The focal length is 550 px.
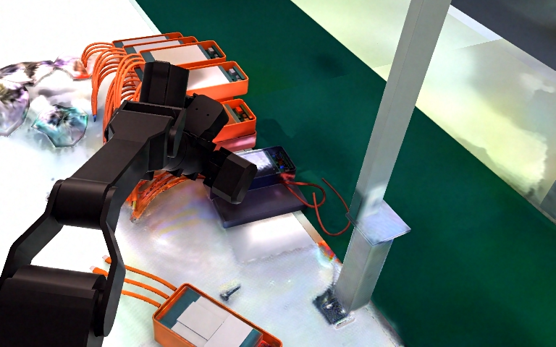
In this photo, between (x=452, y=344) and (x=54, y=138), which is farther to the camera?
(x=54, y=138)

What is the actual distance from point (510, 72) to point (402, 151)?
460 mm

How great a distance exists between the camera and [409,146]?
40.86 inches

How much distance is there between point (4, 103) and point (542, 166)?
99.9 cm

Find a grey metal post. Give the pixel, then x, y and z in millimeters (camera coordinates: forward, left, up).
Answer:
(420, 15), at (481, -126, 139)

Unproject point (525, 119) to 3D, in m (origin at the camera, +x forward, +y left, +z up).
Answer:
(1.150, -0.520, 0.113)

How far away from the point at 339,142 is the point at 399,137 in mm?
431

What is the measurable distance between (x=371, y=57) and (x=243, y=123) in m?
0.48

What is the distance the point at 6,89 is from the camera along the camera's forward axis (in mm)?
1013

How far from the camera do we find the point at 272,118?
1052 mm

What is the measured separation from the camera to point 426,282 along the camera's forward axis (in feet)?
2.63

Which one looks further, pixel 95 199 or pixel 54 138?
pixel 54 138

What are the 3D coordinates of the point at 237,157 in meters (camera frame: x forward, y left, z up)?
(0.752, 0.055, 0.022)

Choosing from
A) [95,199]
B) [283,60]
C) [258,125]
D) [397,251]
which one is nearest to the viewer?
[95,199]

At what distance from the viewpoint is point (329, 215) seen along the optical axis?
0.88m

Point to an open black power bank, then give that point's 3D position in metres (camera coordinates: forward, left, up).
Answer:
(268,168), at (0.899, 0.016, 0.009)

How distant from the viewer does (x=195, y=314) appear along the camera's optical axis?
661 millimetres

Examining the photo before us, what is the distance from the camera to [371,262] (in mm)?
670

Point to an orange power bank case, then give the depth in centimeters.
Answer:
[162,333], 65.3 centimeters

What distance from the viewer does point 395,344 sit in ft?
2.35
